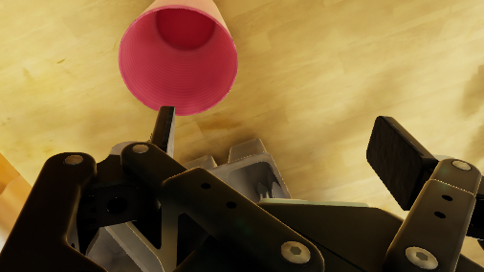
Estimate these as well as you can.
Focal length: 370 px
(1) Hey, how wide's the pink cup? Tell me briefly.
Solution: Somewhere near 76 millimeters.
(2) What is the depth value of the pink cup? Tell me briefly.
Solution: Its depth is about 299 millimeters.
